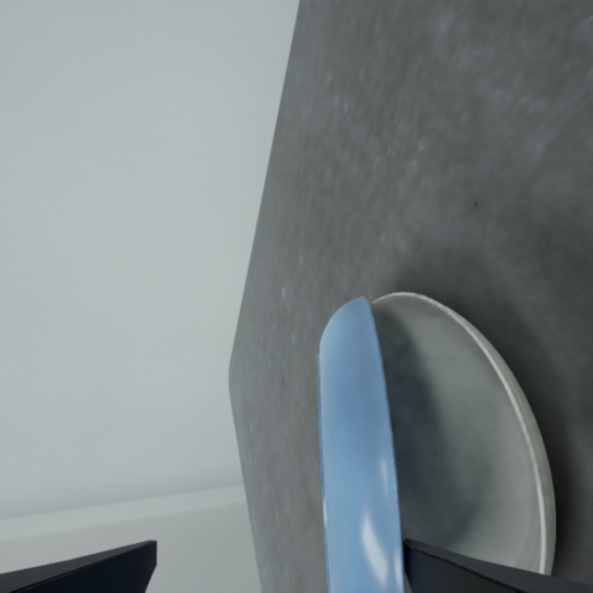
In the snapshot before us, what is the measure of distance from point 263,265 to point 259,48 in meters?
0.303

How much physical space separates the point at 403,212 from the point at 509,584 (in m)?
0.248

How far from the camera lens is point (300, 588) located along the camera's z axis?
0.496 m

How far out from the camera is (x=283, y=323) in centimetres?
57.0

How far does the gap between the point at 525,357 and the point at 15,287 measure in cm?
75.1

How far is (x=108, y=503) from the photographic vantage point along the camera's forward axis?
1.209 meters

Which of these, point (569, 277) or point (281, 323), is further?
point (281, 323)

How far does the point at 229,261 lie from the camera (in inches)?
29.84

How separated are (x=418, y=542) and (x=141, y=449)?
1.078 m

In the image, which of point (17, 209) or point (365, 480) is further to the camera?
point (17, 209)

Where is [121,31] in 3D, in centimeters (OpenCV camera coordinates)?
(-21.0, -31.8, 49.9)

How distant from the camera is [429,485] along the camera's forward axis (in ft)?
0.866

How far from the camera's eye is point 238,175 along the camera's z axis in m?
0.654

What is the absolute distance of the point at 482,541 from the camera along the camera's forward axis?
222 millimetres

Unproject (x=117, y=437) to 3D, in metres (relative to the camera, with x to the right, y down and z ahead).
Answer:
(-0.439, 0.346, 1.015)

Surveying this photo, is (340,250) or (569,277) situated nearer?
(569,277)

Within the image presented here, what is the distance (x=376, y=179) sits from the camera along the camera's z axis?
0.339m

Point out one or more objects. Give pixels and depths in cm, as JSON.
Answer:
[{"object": "blue plate", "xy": [363, 477], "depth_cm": 15.3}]
